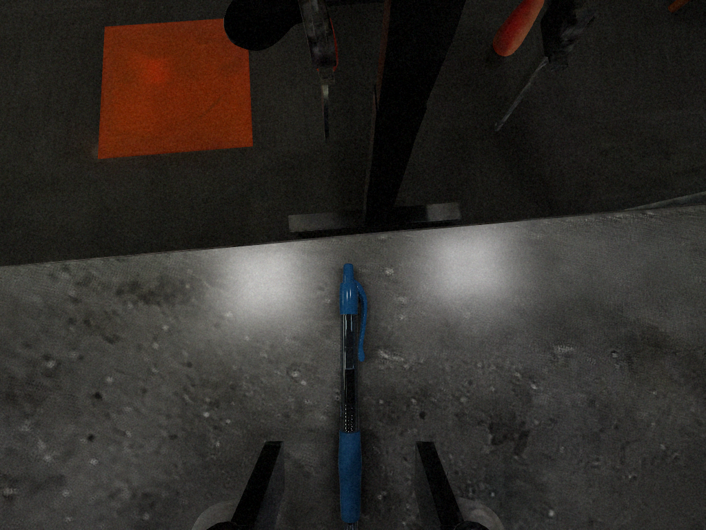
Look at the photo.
I need to move sideways to line up with the spot at pixel x=86, y=463, and the move is 14.0 centimeters left.
In the pointing direction, the distance still to close between the jaws and the blue pen seen at x=349, y=460 is 2.4 centimeters.
With respect to the gripper tips, the lateral displacement of the spot at pixel x=593, y=399 is 13.3 centimeters right.
The z-distance from the camera to the spot at pixel x=593, y=399 is 17.2 centimeters.
